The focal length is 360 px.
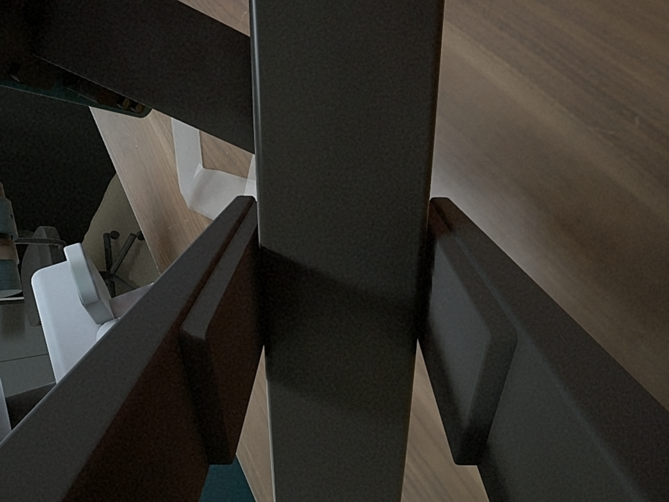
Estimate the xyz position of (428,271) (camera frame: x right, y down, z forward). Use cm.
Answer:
(1.6, 0.3, 6.2)

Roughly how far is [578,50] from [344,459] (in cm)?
24.5

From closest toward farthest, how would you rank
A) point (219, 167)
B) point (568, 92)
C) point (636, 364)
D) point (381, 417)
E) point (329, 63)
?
point (329, 63) → point (381, 417) → point (636, 364) → point (568, 92) → point (219, 167)

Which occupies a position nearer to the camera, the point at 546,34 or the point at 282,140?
the point at 282,140

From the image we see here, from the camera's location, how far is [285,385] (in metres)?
0.066

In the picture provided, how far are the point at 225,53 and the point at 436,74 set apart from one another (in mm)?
55

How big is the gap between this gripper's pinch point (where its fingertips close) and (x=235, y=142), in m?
0.037

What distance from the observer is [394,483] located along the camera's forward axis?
7.7cm

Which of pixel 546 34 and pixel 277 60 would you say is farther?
pixel 546 34

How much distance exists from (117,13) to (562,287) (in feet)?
0.753

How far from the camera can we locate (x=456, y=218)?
6.3 cm

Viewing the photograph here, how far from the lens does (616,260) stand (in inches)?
7.57

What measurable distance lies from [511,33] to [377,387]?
249 millimetres

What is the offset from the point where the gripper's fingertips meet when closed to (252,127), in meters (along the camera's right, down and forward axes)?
(-0.021, -0.029, 0.009)

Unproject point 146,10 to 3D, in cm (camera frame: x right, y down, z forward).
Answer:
(-4.1, -5.3, 8.0)

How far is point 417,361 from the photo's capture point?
0.256 m

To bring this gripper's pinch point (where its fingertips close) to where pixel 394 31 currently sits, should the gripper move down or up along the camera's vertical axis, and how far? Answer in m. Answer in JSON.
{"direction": "up", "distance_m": 0.028}

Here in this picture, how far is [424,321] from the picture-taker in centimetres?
6.4

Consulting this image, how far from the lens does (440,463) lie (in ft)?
0.802

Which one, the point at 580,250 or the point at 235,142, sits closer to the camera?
the point at 235,142

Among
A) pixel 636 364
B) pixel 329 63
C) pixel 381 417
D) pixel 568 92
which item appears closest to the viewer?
pixel 329 63

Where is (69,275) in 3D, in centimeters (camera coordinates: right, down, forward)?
(-51.6, 4.8, 70.7)

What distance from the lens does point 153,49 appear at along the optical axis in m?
0.082

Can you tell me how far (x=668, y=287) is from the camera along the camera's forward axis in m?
0.180

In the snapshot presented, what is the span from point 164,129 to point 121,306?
1.333 ft

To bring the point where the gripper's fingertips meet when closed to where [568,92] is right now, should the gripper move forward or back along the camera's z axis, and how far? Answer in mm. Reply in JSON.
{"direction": "forward", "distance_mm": 129}

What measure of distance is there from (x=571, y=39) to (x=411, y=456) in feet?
0.925
